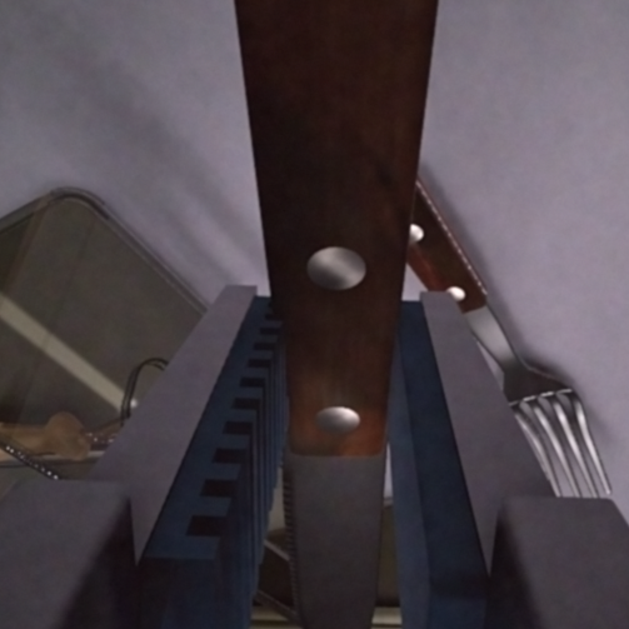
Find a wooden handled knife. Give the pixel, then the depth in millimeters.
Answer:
(319, 210), 66 millimeters

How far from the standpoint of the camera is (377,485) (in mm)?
111

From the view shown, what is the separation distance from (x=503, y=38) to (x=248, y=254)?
9.1 cm

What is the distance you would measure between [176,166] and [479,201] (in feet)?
0.259

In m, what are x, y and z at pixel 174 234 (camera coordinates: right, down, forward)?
(-0.039, -0.022, 0.211)

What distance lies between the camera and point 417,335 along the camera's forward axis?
73 millimetres

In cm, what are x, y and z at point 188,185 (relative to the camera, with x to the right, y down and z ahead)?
(-3.3, -3.4, 19.8)

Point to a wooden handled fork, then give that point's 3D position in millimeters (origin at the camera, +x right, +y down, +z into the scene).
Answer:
(462,279), at (40, -9, 202)

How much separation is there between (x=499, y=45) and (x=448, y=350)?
0.117 m

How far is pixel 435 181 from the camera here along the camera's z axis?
0.630 feet

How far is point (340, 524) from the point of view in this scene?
12.0 centimetres

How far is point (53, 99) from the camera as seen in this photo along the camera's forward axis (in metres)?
0.182

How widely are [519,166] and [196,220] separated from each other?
8.7cm

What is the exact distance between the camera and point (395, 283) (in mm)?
73

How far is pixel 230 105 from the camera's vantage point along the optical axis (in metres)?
0.180

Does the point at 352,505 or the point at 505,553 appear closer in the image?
the point at 505,553

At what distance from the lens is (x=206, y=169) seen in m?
0.194

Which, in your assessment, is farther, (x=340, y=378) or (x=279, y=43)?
(x=340, y=378)

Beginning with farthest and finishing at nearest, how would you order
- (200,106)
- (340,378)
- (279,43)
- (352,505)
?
(200,106) → (352,505) → (340,378) → (279,43)
